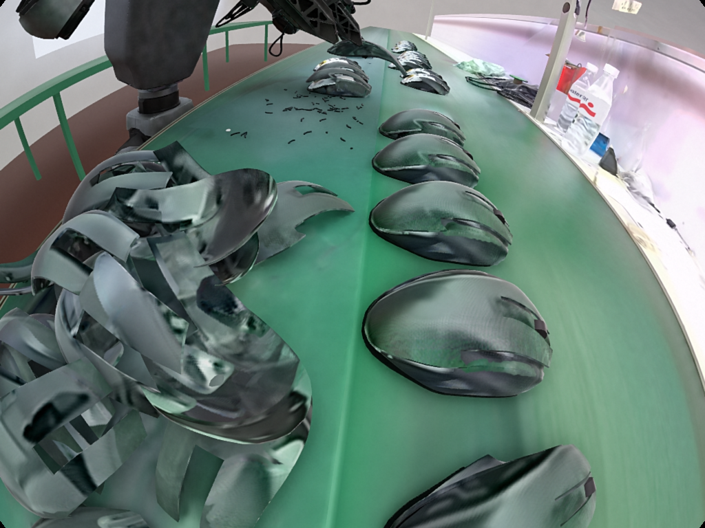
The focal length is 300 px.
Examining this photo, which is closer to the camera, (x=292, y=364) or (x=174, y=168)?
(x=292, y=364)

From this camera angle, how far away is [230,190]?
0.169m

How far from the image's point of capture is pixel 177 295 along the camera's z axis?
5.29 inches

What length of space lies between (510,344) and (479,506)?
0.080 metres

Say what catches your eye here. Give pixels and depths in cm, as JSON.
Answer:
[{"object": "grey mouse shell", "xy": [348, 46], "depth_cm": 36.0}, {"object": "dark computer mouse", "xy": [412, 157], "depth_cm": 27.4}]

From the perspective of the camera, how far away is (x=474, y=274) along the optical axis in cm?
16.5

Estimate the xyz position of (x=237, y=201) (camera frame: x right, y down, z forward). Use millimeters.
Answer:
(-68, -37, 167)

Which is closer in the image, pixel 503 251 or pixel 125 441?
pixel 125 441

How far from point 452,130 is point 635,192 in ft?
1.524

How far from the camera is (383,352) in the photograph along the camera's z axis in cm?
15.4

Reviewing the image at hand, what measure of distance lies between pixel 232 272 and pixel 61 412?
116 millimetres

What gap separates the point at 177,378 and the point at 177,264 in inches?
2.35

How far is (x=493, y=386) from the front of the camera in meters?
0.139

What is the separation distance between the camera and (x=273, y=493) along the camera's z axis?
3.65 inches

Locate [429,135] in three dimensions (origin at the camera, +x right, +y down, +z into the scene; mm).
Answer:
(83, -137, 293)

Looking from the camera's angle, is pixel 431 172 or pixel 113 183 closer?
pixel 113 183

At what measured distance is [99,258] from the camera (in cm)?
11.1

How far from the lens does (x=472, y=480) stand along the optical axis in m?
0.096
